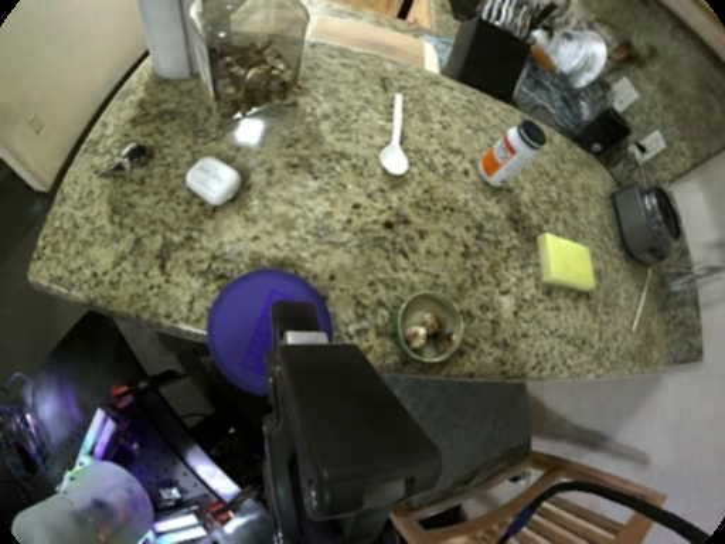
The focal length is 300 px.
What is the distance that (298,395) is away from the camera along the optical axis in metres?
0.067

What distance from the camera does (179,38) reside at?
26.3 cm

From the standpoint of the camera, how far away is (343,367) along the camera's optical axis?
8.3 centimetres

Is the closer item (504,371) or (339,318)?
(339,318)

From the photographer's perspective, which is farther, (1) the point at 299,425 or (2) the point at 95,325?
(2) the point at 95,325

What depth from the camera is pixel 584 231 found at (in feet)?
1.417

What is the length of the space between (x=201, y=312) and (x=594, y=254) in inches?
23.30

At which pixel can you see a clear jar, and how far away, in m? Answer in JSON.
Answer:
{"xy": [255, 71], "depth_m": 0.264}

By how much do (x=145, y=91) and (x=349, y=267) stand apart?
1.331 ft

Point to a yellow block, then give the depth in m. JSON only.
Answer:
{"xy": [555, 251], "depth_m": 0.364}

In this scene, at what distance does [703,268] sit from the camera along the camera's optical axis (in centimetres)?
35.9

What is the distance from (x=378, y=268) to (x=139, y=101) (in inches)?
16.44

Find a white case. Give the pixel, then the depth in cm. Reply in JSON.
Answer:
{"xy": [204, 173], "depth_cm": 27.5}

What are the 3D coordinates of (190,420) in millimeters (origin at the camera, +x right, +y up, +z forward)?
(-704, -605, 991)

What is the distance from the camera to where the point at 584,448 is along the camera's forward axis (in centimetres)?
60.6

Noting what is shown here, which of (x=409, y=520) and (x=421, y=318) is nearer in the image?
(x=421, y=318)

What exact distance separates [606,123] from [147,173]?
0.868 meters

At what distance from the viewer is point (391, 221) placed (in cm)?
33.5

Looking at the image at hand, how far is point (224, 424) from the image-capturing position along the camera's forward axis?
766mm

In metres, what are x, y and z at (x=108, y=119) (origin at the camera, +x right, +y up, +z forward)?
(-0.364, 0.218, 0.283)
